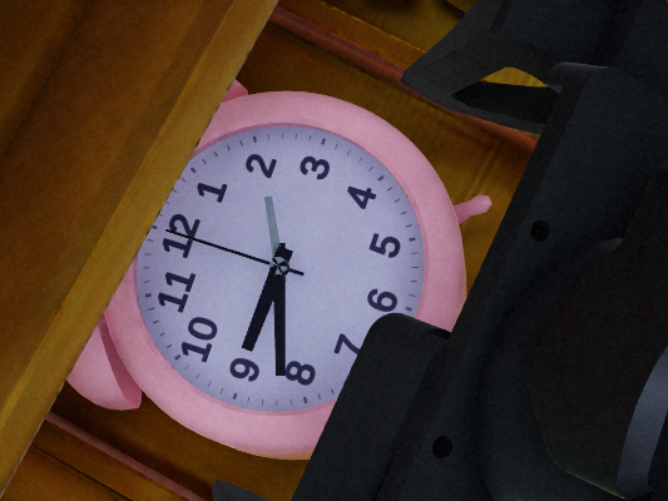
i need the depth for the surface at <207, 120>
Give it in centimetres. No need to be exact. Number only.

25

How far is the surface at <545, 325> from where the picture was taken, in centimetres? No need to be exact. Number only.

27

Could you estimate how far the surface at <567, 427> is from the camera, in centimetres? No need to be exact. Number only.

25

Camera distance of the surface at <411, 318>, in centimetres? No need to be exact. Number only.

30

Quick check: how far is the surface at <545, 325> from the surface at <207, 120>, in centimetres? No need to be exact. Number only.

6

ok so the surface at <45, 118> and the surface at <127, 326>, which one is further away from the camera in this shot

surface at <127, 326>

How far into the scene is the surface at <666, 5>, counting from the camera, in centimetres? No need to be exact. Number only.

31

